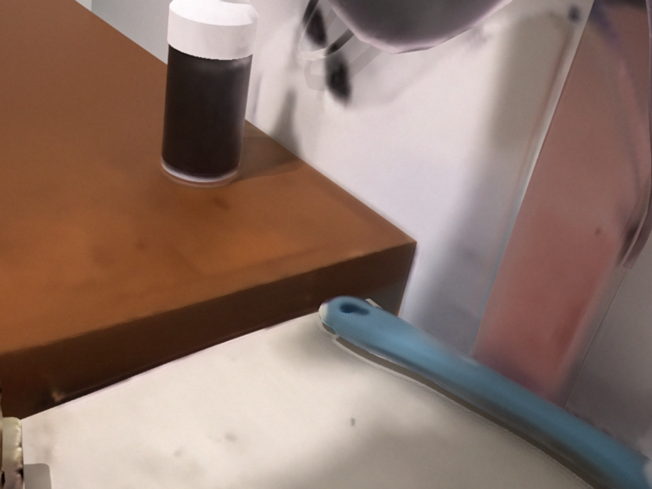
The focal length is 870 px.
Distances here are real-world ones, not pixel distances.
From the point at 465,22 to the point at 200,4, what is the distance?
29.5 centimetres

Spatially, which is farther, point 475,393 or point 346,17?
point 475,393

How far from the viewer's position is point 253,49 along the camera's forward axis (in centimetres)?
48.7

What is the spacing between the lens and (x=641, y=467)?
1.157ft

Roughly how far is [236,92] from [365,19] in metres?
0.33

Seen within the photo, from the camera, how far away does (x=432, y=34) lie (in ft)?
0.61

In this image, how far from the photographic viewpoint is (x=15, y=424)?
303mm

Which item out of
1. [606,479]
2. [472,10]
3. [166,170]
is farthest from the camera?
[166,170]

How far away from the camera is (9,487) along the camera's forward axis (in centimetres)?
27.8

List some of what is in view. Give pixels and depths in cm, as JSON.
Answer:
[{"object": "black white bottle", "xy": [218, 44], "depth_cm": 46.4}, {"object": "blue long handled brush", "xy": [481, 387], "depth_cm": 38.8}]

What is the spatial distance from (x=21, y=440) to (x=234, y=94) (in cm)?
25.0

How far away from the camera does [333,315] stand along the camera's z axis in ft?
1.39

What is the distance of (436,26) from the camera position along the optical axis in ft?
0.60

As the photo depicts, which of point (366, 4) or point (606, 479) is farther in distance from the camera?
point (606, 479)

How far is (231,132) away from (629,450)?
0.28 m

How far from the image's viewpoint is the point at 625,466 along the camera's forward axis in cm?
35.4

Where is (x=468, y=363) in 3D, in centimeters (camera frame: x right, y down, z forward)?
(6.6, 5.5, 40.1)

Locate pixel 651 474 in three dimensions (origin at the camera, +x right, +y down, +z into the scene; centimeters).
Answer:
(13.2, 9.3, 35.0)
